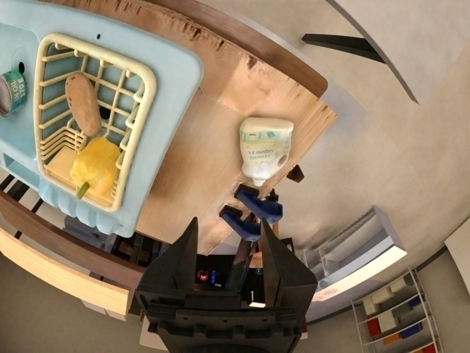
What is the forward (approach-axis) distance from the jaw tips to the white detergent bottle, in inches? 3.2
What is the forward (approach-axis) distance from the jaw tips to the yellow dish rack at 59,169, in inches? 1.3
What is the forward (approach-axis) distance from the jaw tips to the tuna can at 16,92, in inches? 1.2
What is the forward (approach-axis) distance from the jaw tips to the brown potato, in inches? 0.8
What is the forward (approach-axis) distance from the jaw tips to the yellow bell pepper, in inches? 1.0
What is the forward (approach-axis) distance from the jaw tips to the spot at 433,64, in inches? 3.1
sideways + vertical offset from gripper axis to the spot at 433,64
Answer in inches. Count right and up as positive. [12.3, 7.8]
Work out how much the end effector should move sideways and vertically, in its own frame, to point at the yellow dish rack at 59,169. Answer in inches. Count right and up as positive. [-8.4, 1.6]
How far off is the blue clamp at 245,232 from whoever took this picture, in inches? 12.5
